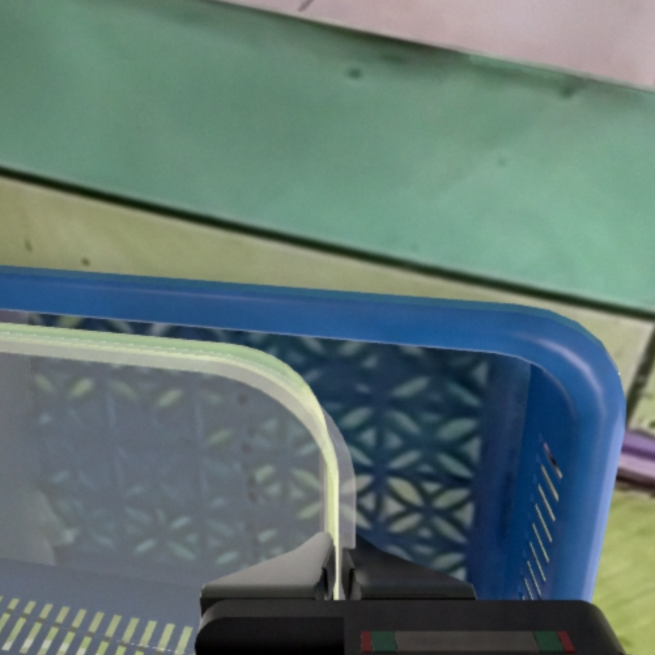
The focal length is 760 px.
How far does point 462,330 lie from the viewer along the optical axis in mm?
180

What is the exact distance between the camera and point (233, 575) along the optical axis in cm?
14.3

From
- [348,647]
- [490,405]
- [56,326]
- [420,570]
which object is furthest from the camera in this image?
[56,326]

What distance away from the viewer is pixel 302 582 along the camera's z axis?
0.136 m

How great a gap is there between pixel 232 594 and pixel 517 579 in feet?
0.459

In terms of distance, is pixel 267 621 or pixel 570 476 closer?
pixel 267 621

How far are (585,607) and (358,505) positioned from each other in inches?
5.43

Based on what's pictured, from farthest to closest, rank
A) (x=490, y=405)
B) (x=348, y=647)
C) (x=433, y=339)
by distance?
(x=490, y=405), (x=433, y=339), (x=348, y=647)

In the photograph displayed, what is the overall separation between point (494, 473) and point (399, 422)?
3.5cm

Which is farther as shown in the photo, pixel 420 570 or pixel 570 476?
pixel 570 476

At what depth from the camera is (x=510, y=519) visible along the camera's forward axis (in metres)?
0.250

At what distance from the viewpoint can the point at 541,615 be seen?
0.126 meters

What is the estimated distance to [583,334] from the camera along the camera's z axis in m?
0.176

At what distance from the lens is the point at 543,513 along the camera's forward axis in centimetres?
21.5

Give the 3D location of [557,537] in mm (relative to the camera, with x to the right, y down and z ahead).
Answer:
(61, 56, 201)

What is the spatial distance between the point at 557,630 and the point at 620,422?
0.073 meters

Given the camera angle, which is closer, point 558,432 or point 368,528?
point 558,432

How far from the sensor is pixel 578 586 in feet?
0.660

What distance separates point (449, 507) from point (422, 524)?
0.039 ft

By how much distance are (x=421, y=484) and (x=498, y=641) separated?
0.134 metres

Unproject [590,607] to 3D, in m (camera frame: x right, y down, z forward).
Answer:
(0.045, 0.048, 0.128)

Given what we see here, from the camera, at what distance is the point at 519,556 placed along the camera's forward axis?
9.46 inches

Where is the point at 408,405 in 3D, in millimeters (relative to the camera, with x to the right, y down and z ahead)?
(26, 25, 242)
